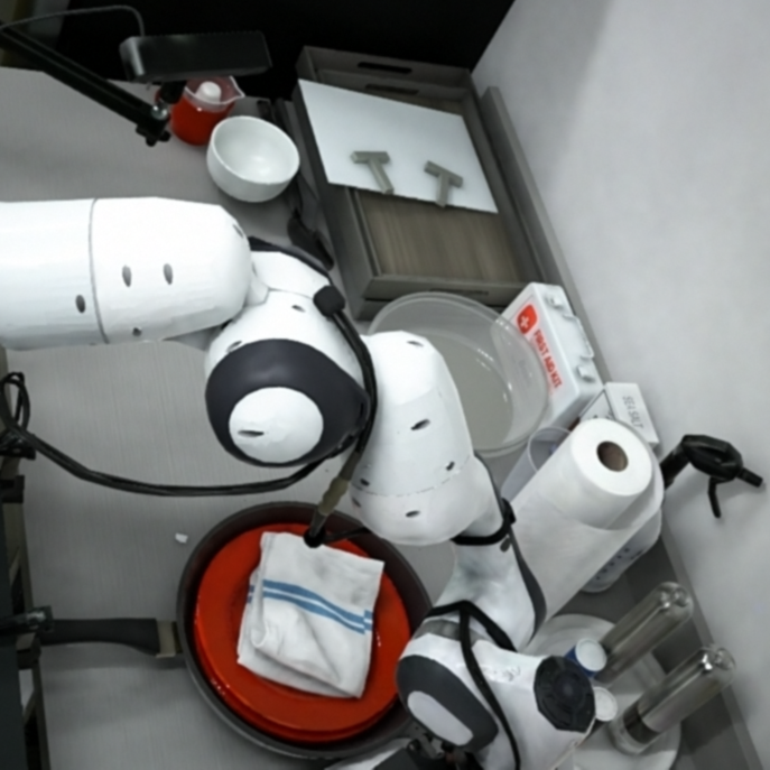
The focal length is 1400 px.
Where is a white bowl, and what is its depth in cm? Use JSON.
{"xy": [256, 175], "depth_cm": 204.6}
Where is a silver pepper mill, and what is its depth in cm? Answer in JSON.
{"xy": [638, 633], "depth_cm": 162.5}
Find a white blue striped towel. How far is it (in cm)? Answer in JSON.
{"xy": [284, 627], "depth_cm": 155.2}
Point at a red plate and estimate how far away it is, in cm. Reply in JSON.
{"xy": [309, 712], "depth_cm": 153.7}
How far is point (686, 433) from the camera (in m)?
1.802
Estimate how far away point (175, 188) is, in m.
1.980
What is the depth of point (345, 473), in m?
1.087
